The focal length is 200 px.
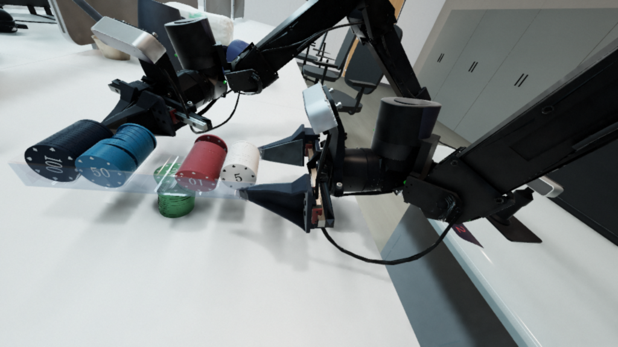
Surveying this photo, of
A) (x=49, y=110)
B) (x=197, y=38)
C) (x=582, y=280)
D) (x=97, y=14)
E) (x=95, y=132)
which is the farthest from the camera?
(x=97, y=14)

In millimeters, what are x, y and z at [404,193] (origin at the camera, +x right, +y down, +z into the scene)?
(108, 22, 233)

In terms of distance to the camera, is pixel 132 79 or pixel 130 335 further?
pixel 132 79

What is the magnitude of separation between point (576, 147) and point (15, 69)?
2.900ft

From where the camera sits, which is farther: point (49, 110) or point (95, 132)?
point (49, 110)

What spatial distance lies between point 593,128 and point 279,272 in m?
0.28

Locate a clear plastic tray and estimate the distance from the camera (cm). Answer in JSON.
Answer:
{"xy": [41, 175], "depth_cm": 17.9}

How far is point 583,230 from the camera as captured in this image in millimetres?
463

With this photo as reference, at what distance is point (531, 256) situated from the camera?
0.35 m

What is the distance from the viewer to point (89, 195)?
246mm

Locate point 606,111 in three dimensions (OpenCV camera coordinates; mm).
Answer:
(194, -41, 133)

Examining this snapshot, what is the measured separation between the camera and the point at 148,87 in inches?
10.86

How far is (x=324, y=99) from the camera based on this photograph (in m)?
0.18

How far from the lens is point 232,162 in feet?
0.70

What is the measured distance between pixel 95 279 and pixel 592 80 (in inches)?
16.11

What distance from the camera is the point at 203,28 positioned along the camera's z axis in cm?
29.7

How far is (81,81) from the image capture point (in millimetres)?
461

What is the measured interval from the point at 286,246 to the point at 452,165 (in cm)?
20.3
